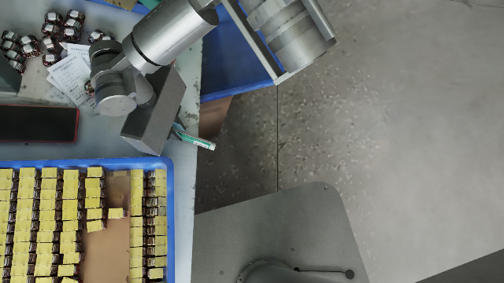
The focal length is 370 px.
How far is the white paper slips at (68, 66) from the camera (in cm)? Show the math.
Real size ≈ 10.7 cm
Edges: (66, 95), (71, 44)
Size in pixels = √((71 − 66)² + (95 − 44)²) = 51 px
Depth = focal length × real size / size in pixels = 370 × 10.7 / 51 = 77.6 cm
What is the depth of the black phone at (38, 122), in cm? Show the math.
Real size ≈ 8.0 cm
Edges: (38, 142), (39, 105)
Size in pixels = √((39 − 38)² + (142 − 105)²) = 37 px
Depth = focal length × real size / size in pixels = 370 × 8.0 / 37 = 80.0 cm
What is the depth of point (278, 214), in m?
1.13
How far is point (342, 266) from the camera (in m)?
1.12
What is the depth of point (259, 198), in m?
1.13
